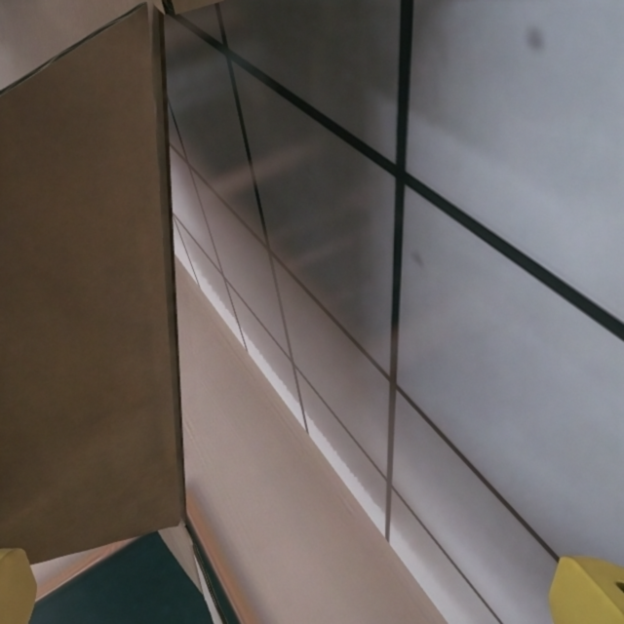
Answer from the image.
<question>Gripper needs to face the surface at <148, 148>. What's the shift across and up/down? Answer in mm.</question>
<answer>25 mm left; 65 mm up</answer>
<question>Please find the distance between the surface at <274, 471> and the gripper's fingertips. Answer in mm.</question>
<answer>373 mm</answer>
<question>What's the left-right separation from the fingertips to the surface at <464, 481>? Answer in mm.</question>
<answer>61 mm right</answer>
<question>How far away does the surface at <464, 481> sit from the point where this was shot? Answer in mm.</question>
<answer>203 mm</answer>
<question>Report the depth value at the surface at <148, 148>. Answer in mm.</question>
<answer>94 mm</answer>
